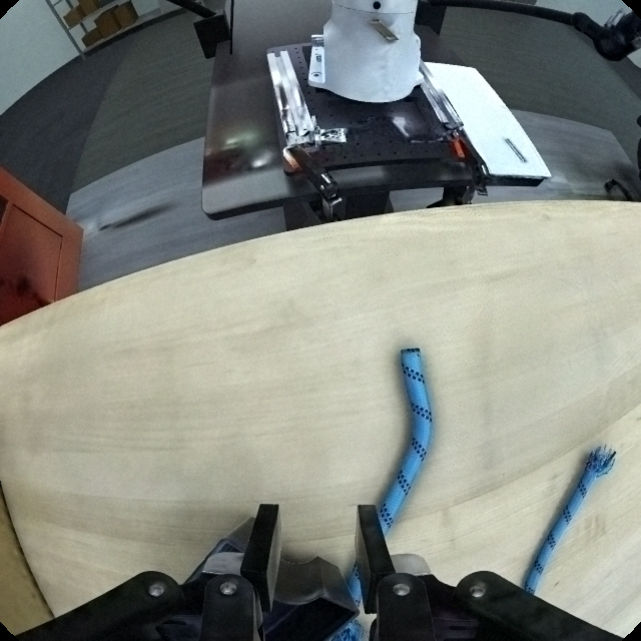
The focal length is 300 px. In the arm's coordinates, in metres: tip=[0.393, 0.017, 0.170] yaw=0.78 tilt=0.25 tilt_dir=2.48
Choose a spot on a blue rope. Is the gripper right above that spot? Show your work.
Blue rope: at (568, 513)
Spot straight below the gripper: (324, 460)
Offset right in the image ≈ 0.211 m
Offset up in the image ≈ -0.075 m
Image right, in the arm's axes = (cos(yaw), sin(yaw)) = (cos(0.78), sin(0.78)) = (0.711, 0.703)
Image up, in the arm's axes = (-sin(yaw), cos(yaw)) = (-0.703, 0.711)
Move = offset right * image right + offset up * image up = 0.211 * (0.711, 0.703) + (-0.075) * (-0.703, 0.711) = (0.203, 0.095) m
Goal = tip + move = (0.393, 0.017) + (0.203, 0.095) = (0.596, 0.112) m
Distance to move = sqrt(0.203^2 + 0.095^2) = 0.224 m
Lined up (within 0.02 m)? 0.224 >= 0.02, so no
